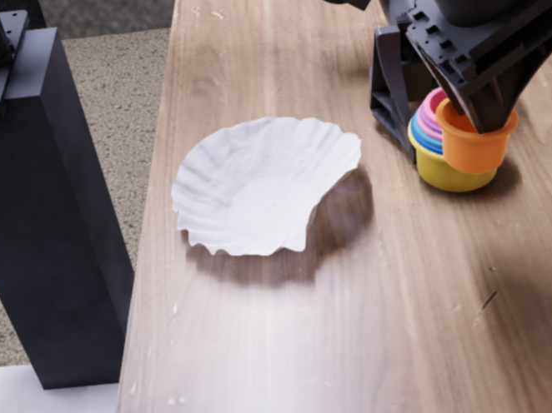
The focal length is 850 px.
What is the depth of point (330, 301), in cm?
66.2
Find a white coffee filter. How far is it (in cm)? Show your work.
Position in the image: (298, 161)
Edge pixels: (172, 184), (333, 187)
Size in the image = √((333 − 172)² + (187 − 184)²) = 161 px
True size ≈ 13.8 cm
Distance from the camera = focal length × true size ÷ size in the image = 850 × 13.8 ÷ 161 = 72.9 cm
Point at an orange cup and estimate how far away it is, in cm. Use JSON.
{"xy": [464, 140], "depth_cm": 60.8}
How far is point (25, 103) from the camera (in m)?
0.914
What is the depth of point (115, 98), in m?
2.416
